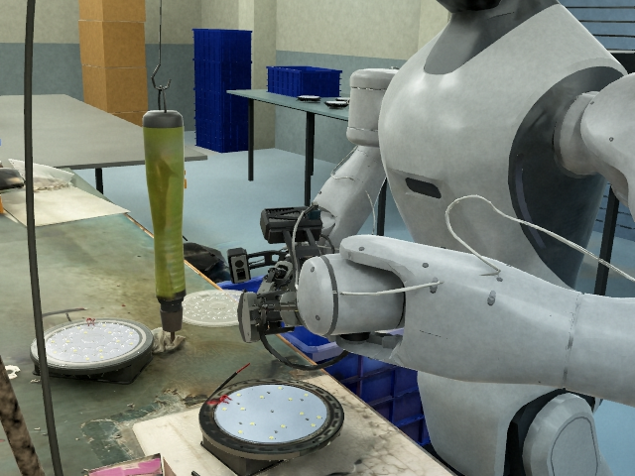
Report the depth value at the white sheet seen at <62, 210>. Measure in inches. A rough figure will do.
Answer:
86 in.
Depth of the green power screwdriver seen at <171, 251> from the viewer in inches? A rough figure will do.
Answer:
31 in.
what is distance of pixel <130, 411> to the camera
Measure in inches. A rough figure will do.
Answer:
43 in.
What's the distance from my viewpoint to pixel <227, 359> in inches? A rough figure will do.
Answer:
50 in.
Can you see whether pixel <488, 469> or pixel <592, 178> is farther from the camera?
Answer:
Pixel <488, 469>.
For pixel <307, 407> and pixel <450, 76>, which is farther from the camera?
Answer:
Pixel <307, 407>.
Is pixel <246, 469> more distant from the camera than 50 in? (Y/N)
Answer:
N.
